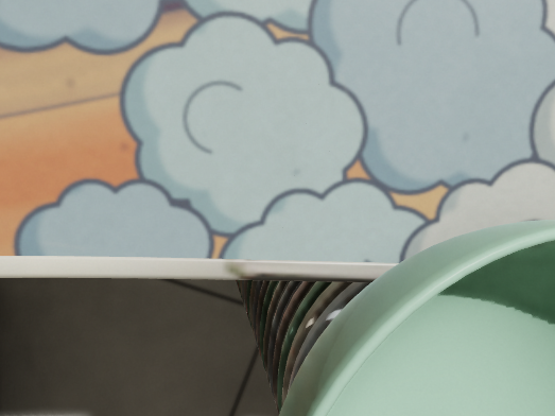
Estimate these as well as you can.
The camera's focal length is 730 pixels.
Please give distance of the spot at (x=148, y=119) from the spot at (x=486, y=31). I need it in cm. Use a full sentence. Answer: Taking depth into account, the spot at (x=148, y=119) and the spot at (x=486, y=31) are 6.1 centimeters apart.
Estimate depth: the spot at (x=206, y=388). I need it in cm. Use a full sentence. Answer: Relative to the camera, the spot at (x=206, y=388) sits at a depth of 41.7 centimeters.
Give me the depth of the spot at (x=87, y=286). I need it in cm. Use a full sentence. Answer: Looking through the camera, the spot at (x=87, y=286) is about 39.6 centimeters away.
I'd like the distance from the camera to the spot at (x=328, y=31). I need it in cm. Use a full sentence. Answer: In camera coordinates, the spot at (x=328, y=31) has a depth of 12.4 centimeters.
